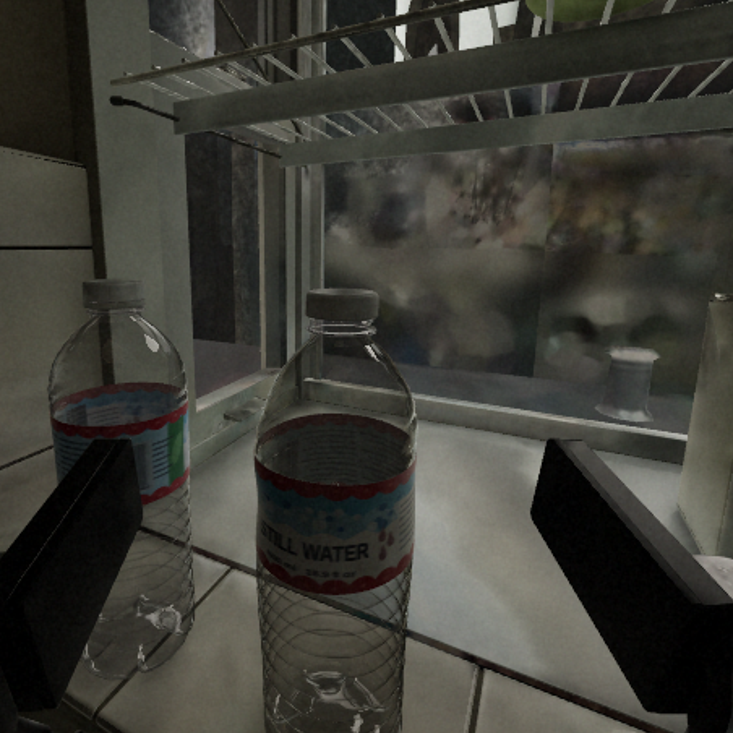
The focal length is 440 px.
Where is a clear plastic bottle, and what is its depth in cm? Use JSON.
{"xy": [334, 411], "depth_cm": 15.0}
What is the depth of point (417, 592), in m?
0.279
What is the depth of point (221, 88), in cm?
42.7
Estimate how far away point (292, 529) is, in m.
0.157
